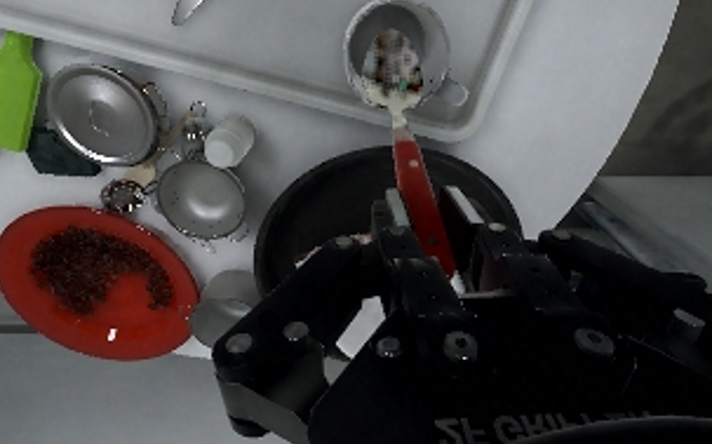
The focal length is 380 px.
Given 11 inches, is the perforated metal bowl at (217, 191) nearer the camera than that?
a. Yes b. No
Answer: b
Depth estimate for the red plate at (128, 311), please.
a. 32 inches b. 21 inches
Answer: b
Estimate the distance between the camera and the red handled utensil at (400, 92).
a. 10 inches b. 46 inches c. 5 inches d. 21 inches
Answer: a
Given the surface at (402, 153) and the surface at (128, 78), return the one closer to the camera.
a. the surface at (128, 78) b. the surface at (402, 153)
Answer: b
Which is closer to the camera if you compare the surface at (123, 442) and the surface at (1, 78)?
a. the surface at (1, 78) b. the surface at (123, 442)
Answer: a
